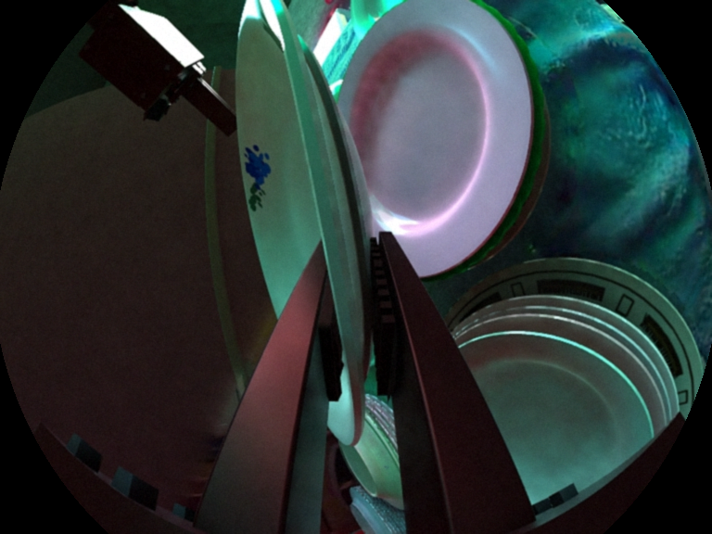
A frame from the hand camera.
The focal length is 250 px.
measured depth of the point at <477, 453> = 17 mm.
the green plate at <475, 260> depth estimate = 130 mm.
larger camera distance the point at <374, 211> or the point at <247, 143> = The point at <374, 211>.
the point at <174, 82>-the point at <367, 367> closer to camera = The point at <367, 367>.
